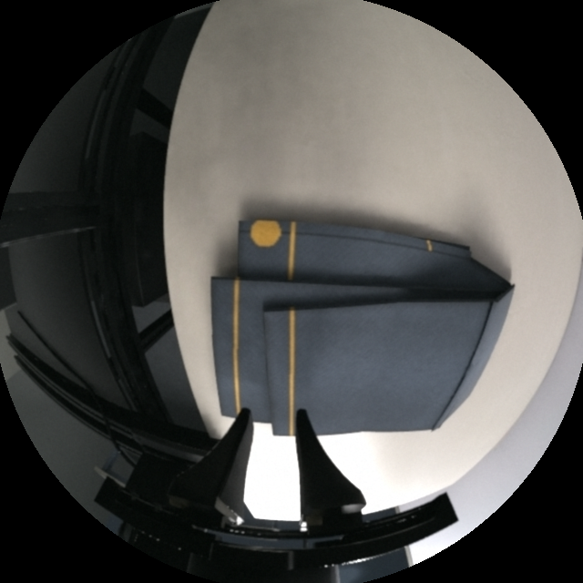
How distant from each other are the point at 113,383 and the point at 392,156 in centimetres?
33.9

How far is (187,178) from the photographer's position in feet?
0.341

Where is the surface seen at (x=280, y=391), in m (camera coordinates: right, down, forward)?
(-0.008, 0.067, 0.128)

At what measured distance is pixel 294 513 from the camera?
29.5 cm

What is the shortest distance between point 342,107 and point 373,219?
0.076m

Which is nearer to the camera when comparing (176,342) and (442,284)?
(442,284)

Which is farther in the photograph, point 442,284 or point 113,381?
point 113,381

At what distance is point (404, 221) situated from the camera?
11.1cm

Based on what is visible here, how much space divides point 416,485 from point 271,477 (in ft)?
1.214

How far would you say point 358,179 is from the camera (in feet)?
0.342

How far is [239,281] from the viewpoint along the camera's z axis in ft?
0.358

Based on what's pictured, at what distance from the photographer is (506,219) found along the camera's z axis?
0.103 metres

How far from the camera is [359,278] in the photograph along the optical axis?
0.369 feet

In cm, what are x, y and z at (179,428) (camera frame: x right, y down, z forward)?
(-13.0, 16.0, 17.9)

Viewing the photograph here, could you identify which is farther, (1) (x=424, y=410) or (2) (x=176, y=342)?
(2) (x=176, y=342)

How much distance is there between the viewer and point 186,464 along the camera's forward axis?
147mm

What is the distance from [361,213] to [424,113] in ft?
0.326

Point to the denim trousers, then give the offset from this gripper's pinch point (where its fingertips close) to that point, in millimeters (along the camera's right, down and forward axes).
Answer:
(308, 312), offset (20, -68, -4)
